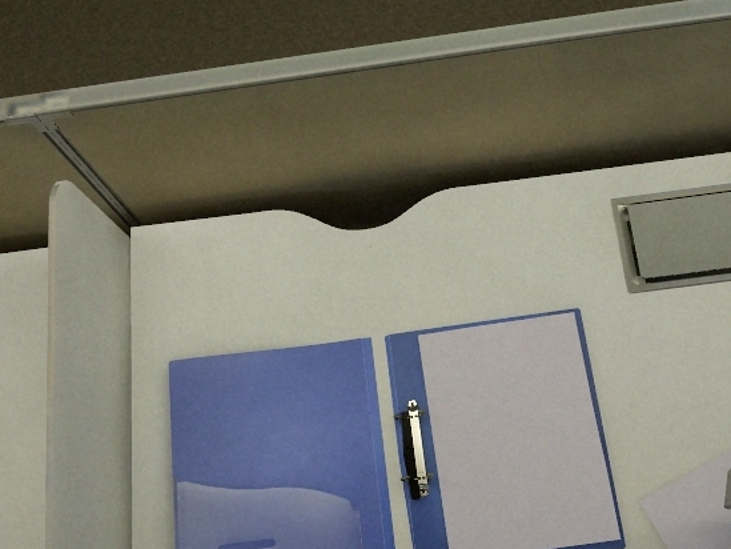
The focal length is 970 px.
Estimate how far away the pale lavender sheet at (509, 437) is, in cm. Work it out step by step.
Physical size: about 20.9 cm
Edges: (434, 449), (596, 425)
Apparent size = sqrt((596 - 434)^2 + (449 - 425)^2) = 164 px
Distance = focal length * physical size / apparent size = 970 * 20.9 / 164 = 123.6 cm
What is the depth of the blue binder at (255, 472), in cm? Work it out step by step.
Physical size: about 27.3 cm
Edges: (173, 482), (384, 458)
Apparent size = sqrt((384 - 173)^2 + (482 - 458)^2) = 212 px
Distance = focal length * physical size / apparent size = 970 * 27.3 / 212 = 124.9 cm
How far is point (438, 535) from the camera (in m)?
1.22
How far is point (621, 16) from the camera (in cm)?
111.7
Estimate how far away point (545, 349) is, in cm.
128.4
